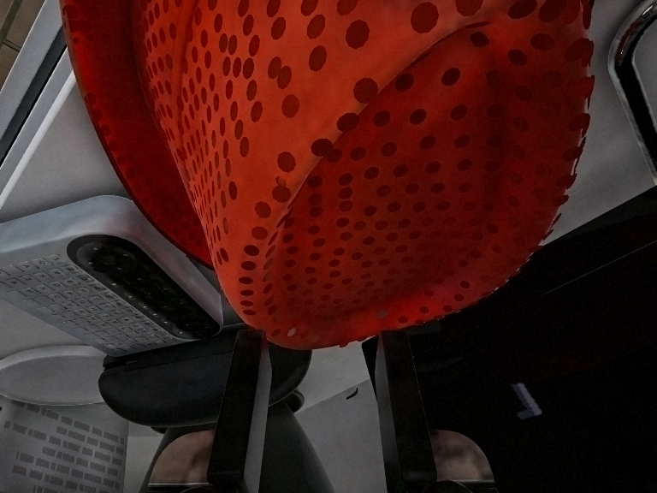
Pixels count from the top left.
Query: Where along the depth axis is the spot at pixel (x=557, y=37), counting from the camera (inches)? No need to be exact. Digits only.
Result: 3
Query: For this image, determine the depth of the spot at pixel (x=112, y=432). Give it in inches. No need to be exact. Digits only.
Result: 16
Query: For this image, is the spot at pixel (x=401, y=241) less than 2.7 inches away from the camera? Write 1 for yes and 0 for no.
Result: 0
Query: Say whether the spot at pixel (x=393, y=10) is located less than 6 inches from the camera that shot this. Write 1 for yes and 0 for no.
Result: 1
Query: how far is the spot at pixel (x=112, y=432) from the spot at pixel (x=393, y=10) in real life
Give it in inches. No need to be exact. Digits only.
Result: 19
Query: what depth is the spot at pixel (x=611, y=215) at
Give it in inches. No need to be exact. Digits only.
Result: 9
